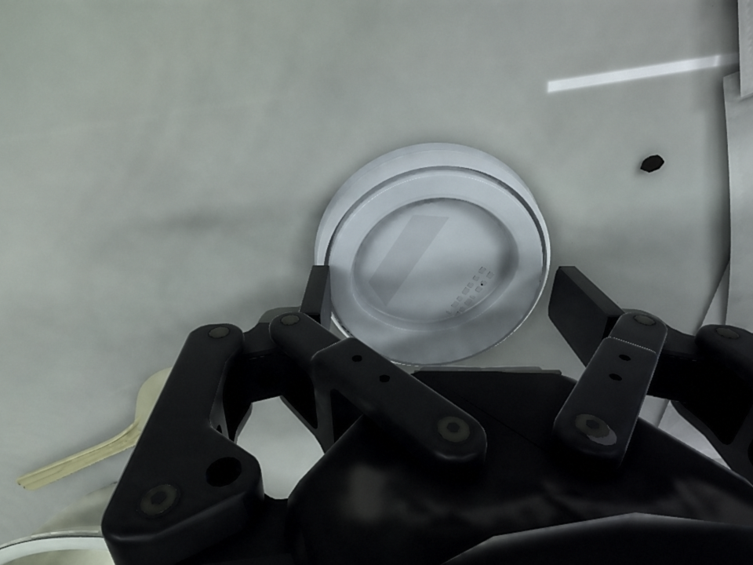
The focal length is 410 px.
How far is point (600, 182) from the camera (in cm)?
16.3
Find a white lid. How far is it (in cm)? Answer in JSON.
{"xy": [395, 234], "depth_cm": 15.8}
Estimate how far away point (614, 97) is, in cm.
14.9
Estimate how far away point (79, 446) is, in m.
0.23
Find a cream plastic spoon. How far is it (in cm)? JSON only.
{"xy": [56, 468], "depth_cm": 22.6}
